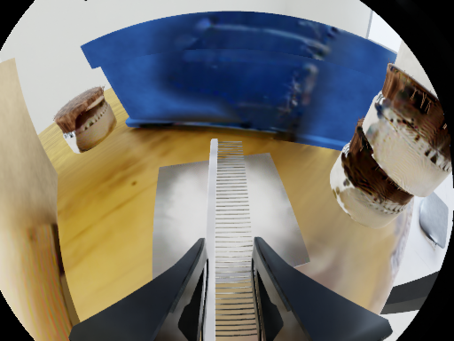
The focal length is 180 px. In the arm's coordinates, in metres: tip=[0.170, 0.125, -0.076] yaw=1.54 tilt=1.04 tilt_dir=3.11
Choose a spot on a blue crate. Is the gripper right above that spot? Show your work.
Blue crate: pixel (230, 77)
Going straight down, the gripper lands at: (229, 253)
Gap right in the picture: about 0.006 m
Gap up in the picture: about 0.136 m
Picture right, in the arm's axes = (cos(yaw), sin(yaw)) = (cos(1.54), sin(1.54)) = (0.031, 1.000)
Picture up, in the arm's axes = (-sin(yaw), cos(yaw)) = (-1.000, 0.031)
Move = gap right * picture right + gap up * picture up = 0.006 * (0.031, 1.000) + 0.136 * (-1.000, 0.031) = (-0.136, 0.010) m
New position = tip + move = (0.170, 0.125) + (-0.136, 0.010) = (0.034, 0.135) m
Length of the move = sqrt((-0.136)^2 + 0.010^2) = 0.136 m
Lined up (within 0.02 m)? 0.136 >= 0.02, so no
